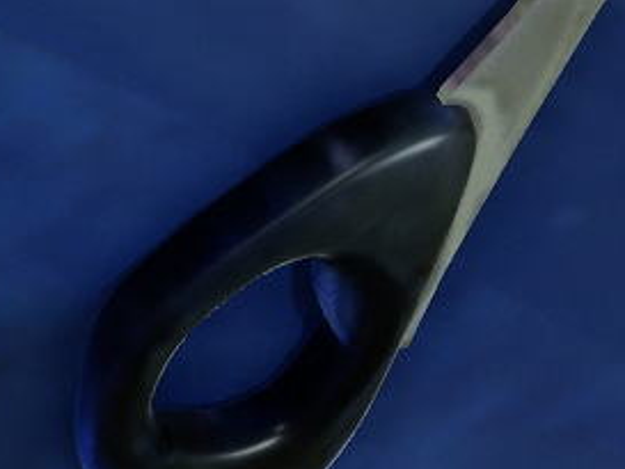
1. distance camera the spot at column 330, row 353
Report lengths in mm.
225
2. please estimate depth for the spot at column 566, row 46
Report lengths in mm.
204
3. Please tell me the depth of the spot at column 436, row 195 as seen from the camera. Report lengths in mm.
206
